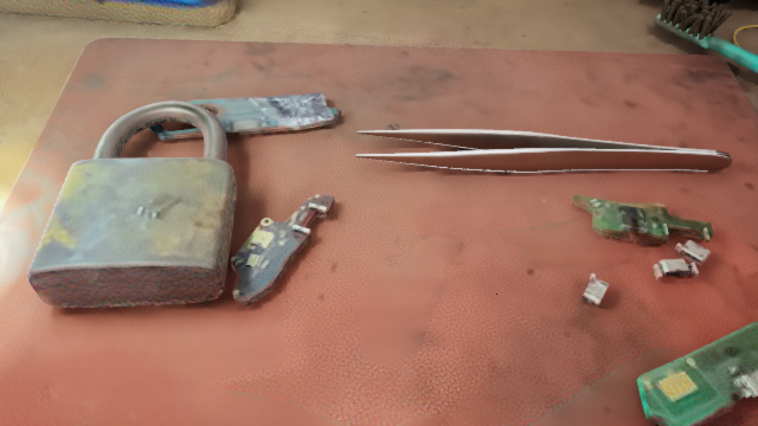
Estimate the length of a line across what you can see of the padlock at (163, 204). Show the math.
Actual size ≈ 4.6 cm
Edge pixels: (55, 204), (235, 204)
Apparent size = 235 - 55 = 180 px
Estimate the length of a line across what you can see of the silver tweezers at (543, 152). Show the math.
Actual size ≈ 1.2 cm
Edge pixels: (543, 171), (544, 133)
Apparent size = √((544 - 543)² + (171 - 133)²) = 38 px
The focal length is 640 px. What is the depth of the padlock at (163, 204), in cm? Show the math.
Depth = focal length × actual size / apparent size = 640 × 4.6 / 180 = 16.4 cm
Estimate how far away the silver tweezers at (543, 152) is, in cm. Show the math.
Depth = focal length × actual size / apparent size = 640 × 1.2 / 38 = 20.2 cm
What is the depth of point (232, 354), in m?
0.161
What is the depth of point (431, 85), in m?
0.237
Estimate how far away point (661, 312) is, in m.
0.173
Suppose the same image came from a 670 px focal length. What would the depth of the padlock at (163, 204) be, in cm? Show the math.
Depth = focal length × actual size / apparent size = 670 × 4.6 / 180 = 17.1 cm
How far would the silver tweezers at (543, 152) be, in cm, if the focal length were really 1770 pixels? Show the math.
Depth = focal length × actual size / apparent size = 1770 × 1.2 / 38 = 55.9 cm
